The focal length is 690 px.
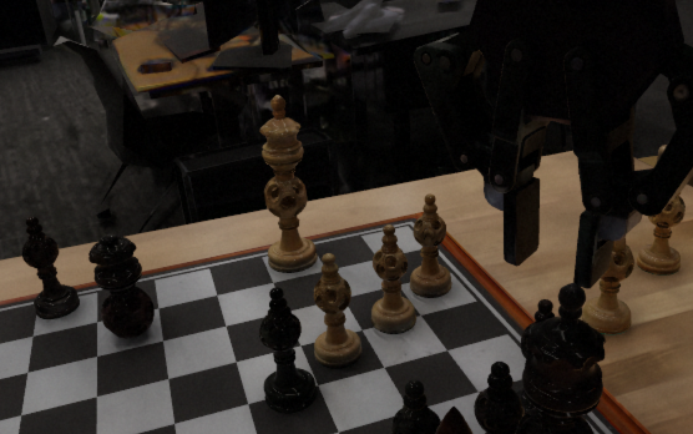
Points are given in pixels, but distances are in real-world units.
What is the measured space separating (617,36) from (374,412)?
221 millimetres

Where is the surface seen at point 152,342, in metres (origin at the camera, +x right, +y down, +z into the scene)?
(-0.121, 0.079, 0.436)

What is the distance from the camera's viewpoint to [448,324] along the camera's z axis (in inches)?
16.87

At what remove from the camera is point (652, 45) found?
0.783 feet

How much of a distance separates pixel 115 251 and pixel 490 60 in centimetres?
24.7

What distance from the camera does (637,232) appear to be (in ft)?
1.82

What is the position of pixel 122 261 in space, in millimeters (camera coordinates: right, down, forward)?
(-133, 26, 413)

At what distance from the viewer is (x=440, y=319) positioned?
0.43m

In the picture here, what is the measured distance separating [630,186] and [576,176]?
0.41 metres

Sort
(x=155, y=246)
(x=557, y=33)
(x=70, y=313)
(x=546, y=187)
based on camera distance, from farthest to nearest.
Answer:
(x=546, y=187) → (x=155, y=246) → (x=70, y=313) → (x=557, y=33)

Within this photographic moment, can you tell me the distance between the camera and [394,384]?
1.254 feet

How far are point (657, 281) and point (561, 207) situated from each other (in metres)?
0.13

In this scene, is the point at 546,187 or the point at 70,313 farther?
the point at 546,187

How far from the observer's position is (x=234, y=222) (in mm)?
628

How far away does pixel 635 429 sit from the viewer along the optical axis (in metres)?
0.34

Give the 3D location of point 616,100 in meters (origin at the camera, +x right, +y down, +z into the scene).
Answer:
(0.101, -0.044, 0.257)

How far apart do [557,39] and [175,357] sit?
28.7 cm

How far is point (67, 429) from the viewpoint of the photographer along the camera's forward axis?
0.37m

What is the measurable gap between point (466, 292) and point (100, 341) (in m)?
0.24

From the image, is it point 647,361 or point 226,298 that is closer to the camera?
point 647,361

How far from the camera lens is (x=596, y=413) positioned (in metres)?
0.35

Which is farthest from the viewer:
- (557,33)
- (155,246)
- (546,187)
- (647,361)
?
(546,187)

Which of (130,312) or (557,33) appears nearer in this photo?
(557,33)
